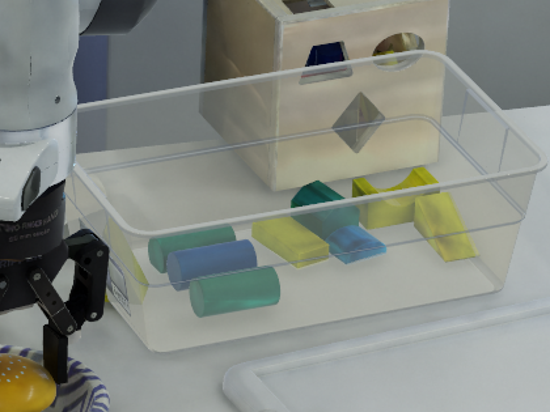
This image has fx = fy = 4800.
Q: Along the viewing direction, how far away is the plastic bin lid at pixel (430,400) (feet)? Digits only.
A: 11.0
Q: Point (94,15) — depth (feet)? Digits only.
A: 10.5
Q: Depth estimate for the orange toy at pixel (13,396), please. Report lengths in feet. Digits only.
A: 10.6
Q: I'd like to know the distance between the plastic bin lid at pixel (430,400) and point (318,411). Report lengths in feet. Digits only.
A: 0.3
